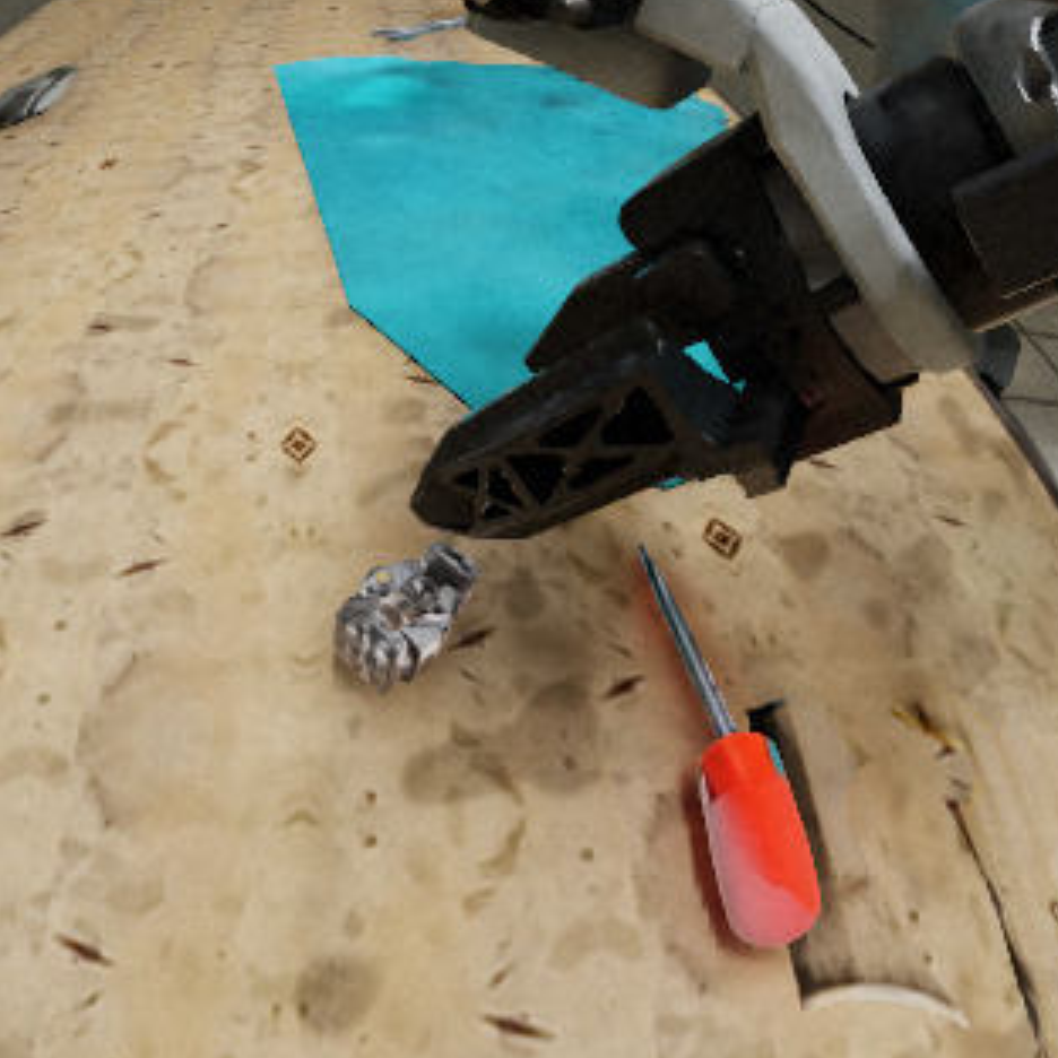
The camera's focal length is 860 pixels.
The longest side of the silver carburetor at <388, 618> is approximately 43 mm.
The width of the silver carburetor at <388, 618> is 27 mm.
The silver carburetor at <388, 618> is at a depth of 206 mm.
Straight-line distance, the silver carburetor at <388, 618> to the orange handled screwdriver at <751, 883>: 106 mm.
